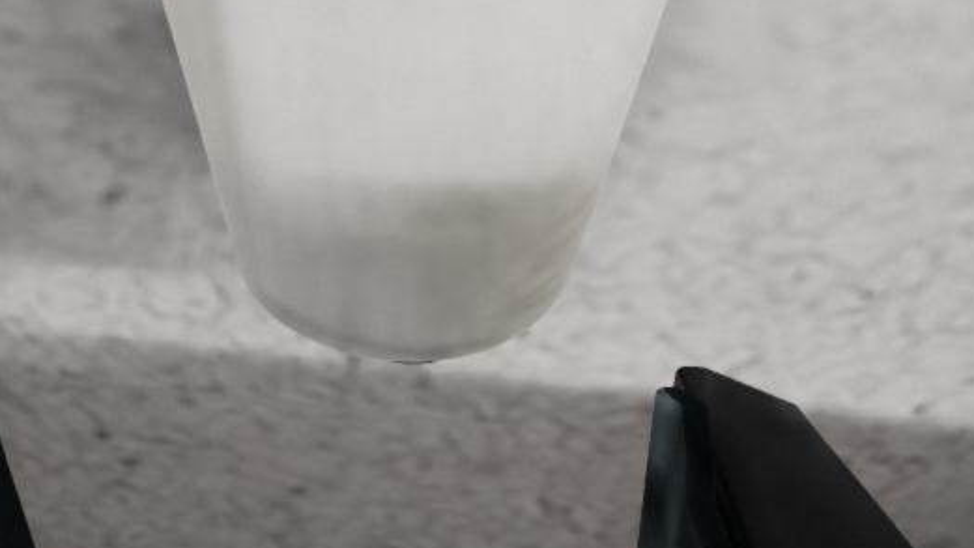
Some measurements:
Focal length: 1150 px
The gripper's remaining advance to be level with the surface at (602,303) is 6.7 cm.
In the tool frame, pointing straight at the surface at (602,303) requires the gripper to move down.
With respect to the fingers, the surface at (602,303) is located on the right.
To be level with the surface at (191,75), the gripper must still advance 2.1 cm.
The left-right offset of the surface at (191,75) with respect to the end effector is 1.4 cm left.
